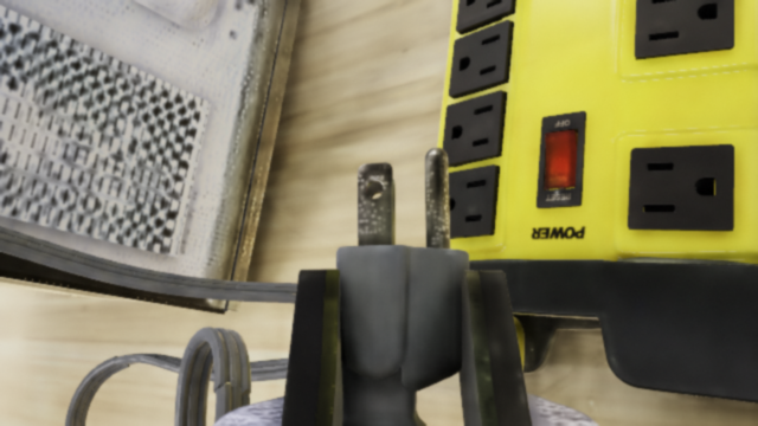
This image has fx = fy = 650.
<question>How far forward must the end effector still travel before its fingertips draw even with the grey power cord located at (x=210, y=349)?</question>
<answer>~33 mm</answer>
<question>Say whether the arm needs to shift left or right to align with the grey power cord located at (x=210, y=349).</question>
<answer>Left</answer>
